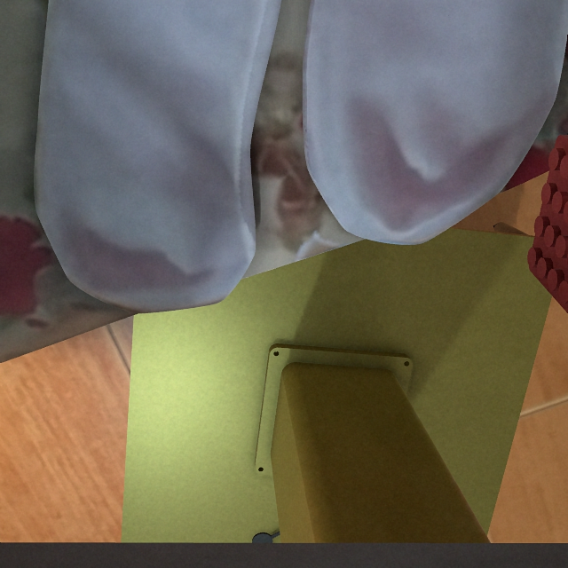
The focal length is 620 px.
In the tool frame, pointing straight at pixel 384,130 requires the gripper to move down.
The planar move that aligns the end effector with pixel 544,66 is 100 mm right and 1 mm up.
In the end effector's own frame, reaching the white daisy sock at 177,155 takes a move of 32 mm left, 28 mm down and 118 mm forward.
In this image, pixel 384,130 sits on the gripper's right.
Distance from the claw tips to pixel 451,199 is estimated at 145 mm.
